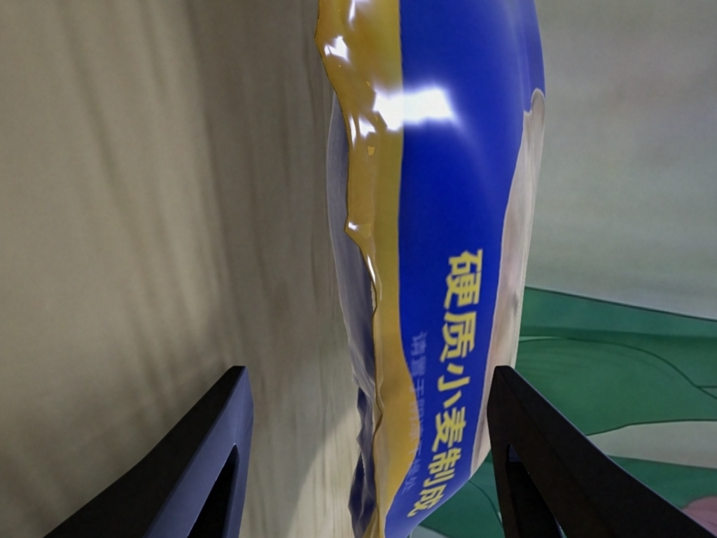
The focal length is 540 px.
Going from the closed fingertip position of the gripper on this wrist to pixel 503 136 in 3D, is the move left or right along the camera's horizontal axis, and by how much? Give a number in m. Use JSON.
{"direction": "right", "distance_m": 0.027}

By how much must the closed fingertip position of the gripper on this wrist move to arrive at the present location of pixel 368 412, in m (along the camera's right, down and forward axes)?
(0.000, 0.014, 0.034)

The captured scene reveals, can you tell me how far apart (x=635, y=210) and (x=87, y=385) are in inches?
17.69

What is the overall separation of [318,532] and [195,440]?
15.3 cm

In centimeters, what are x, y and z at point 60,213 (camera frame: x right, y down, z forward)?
(-3.4, -0.6, 6.2)

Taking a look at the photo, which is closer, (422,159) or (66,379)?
(66,379)

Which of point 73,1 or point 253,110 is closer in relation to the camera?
point 73,1

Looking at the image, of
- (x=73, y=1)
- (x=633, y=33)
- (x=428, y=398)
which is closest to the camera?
(x=73, y=1)

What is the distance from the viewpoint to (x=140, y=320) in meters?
0.08

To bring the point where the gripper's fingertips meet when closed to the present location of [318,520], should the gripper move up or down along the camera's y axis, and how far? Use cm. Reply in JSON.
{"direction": "down", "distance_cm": 7.3}

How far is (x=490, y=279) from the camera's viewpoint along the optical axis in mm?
121

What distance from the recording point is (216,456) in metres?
0.09

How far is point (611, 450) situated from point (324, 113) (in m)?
0.60

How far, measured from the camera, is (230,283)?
0.341 ft

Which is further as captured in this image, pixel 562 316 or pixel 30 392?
pixel 562 316

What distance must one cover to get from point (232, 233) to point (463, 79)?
0.165 feet

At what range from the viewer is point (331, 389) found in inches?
7.47

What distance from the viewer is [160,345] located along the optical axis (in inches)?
3.39

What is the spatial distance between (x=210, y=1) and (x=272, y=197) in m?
0.04

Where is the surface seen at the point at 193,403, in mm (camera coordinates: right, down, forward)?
(-30, 25, 99)

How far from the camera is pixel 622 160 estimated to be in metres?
0.41

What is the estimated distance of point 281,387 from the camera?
14.2 centimetres

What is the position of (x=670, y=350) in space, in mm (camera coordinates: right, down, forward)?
(310, 81, 537)

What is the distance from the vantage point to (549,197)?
1.501 feet

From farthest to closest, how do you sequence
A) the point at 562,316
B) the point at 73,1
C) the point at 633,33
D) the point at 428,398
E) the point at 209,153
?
the point at 562,316
the point at 633,33
the point at 428,398
the point at 209,153
the point at 73,1

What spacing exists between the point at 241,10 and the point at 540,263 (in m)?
0.48

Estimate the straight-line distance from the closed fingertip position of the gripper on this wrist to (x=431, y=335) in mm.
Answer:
17
